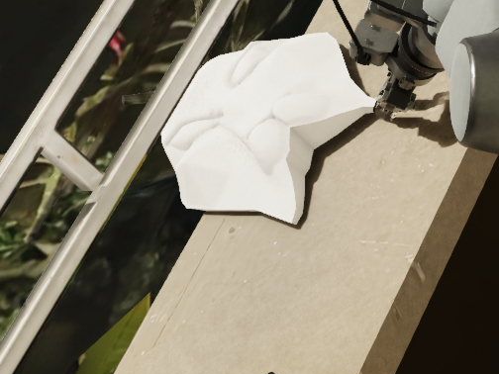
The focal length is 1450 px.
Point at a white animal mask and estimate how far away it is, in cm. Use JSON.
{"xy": [235, 160], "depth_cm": 182.0}
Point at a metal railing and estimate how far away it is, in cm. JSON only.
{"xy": [63, 152], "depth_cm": 173.7}
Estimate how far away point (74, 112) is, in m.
3.409
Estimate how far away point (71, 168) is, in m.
1.745
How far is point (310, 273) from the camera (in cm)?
166.5
